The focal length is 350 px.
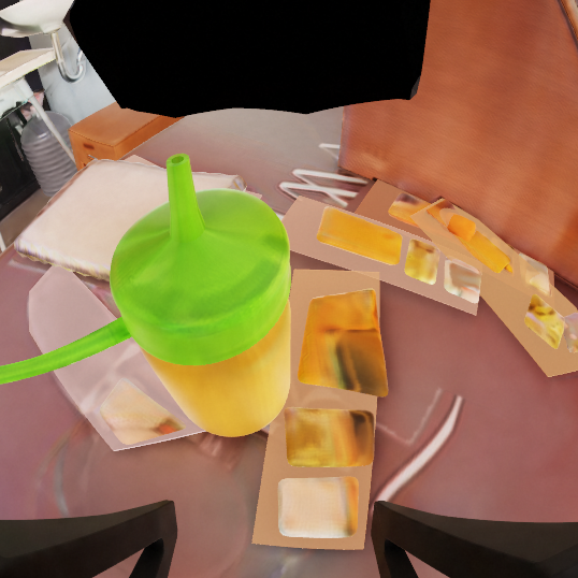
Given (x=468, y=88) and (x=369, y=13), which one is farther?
(x=468, y=88)

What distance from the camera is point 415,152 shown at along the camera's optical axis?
0.270 m

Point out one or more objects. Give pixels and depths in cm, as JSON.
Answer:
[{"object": "flat tan packaging", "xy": [383, 198], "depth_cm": 29.4}]

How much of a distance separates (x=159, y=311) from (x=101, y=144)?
981 millimetres

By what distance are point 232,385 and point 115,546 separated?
71mm

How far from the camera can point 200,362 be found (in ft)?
0.341

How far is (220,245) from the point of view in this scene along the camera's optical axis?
0.335 feet

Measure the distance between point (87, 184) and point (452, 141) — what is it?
0.316 metres

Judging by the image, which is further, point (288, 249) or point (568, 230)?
point (568, 230)

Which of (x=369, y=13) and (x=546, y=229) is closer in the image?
(x=369, y=13)

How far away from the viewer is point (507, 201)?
0.243m

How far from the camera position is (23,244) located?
9.13 inches

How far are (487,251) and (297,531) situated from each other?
0.762ft

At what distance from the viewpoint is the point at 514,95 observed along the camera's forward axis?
0.187 metres

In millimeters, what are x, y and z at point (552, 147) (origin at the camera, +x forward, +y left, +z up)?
(191, -191, 98)

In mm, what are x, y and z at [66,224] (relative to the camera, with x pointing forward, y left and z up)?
(247, 182, 52)

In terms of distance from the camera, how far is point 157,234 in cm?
10.5

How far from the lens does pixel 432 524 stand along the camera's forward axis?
0.060 metres
